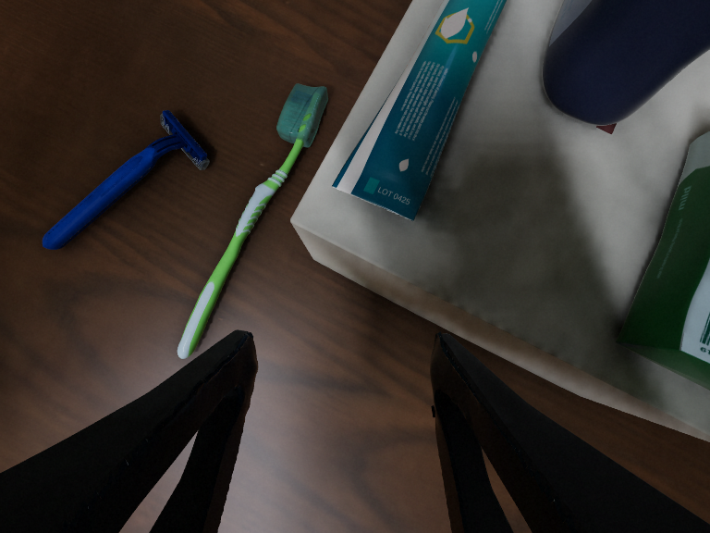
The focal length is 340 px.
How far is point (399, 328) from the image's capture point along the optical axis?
0.711 ft

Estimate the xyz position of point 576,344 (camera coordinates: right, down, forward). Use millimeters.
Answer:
(82, 29, 126)

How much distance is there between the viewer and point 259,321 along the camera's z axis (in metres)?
0.216

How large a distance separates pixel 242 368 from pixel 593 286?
0.417ft

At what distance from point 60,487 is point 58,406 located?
22.8 centimetres

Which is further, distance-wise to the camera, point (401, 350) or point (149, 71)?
point (149, 71)

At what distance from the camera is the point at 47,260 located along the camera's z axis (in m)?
0.219

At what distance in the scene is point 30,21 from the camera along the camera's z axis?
0.241 metres

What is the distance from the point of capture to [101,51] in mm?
239

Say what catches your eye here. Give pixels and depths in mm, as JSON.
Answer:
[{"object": "teal toothpaste tube", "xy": [415, 111], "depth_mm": 120}, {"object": "blue razor", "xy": [128, 169], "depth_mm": 209}]

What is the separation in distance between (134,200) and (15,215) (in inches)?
3.03

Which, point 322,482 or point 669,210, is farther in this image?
point 322,482

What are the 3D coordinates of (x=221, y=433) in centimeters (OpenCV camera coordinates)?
(-3.2, 4.0, 8.2)

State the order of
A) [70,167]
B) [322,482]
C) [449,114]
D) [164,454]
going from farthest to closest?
1. [70,167]
2. [322,482]
3. [449,114]
4. [164,454]

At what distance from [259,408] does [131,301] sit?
106 millimetres

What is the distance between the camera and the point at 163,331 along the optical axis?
8.43 inches

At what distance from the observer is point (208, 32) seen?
9.54 inches

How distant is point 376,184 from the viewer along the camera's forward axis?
0.122 meters
